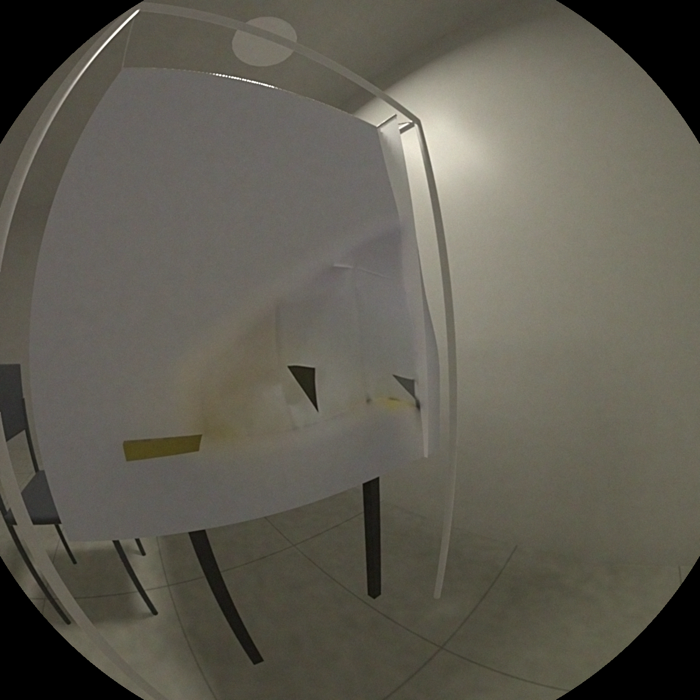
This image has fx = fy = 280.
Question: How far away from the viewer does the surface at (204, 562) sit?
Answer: 14.9 inches

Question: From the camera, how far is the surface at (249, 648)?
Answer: 15.1 inches

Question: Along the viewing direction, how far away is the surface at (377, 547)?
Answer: 27.1 inches

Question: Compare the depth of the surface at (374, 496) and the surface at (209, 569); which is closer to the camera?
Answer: the surface at (209, 569)

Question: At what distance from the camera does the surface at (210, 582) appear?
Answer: 14.8 inches

